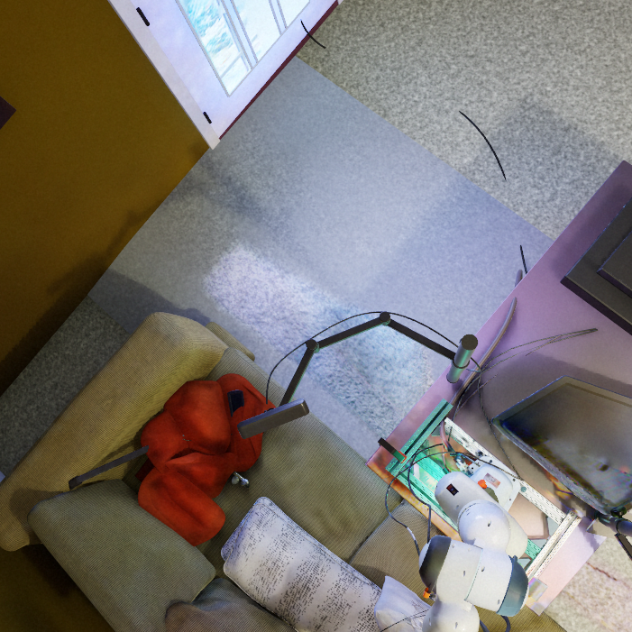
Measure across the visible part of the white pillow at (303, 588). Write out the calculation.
True size ~ 25.5 cm
Edges: (281, 618), (329, 554)
Size in pixels = sqrt((329 - 281)**2 + (618 - 554)**2) = 80 px
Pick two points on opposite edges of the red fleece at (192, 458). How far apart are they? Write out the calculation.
True size ~ 57.1 cm
Edges: (160, 520), (236, 374)
Size in pixels = sqrt((236 - 160)**2 + (520 - 374)**2) = 165 px
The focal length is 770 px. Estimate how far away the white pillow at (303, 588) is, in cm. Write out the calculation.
Distance from the camera = focal length * true size / size in pixels = 770 * 25.5 / 80 = 245.4 cm
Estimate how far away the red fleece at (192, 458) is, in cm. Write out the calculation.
Distance from the camera = focal length * true size / size in pixels = 770 * 57.1 / 165 = 266.5 cm
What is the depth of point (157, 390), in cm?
253.3
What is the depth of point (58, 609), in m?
2.709
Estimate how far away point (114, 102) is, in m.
2.621
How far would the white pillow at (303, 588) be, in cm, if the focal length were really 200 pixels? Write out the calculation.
Distance from the camera = focal length * true size / size in pixels = 200 * 25.5 / 80 = 63.8 cm
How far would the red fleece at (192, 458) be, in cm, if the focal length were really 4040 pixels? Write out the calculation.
Distance from the camera = focal length * true size / size in pixels = 4040 * 57.1 / 165 = 1398.1 cm
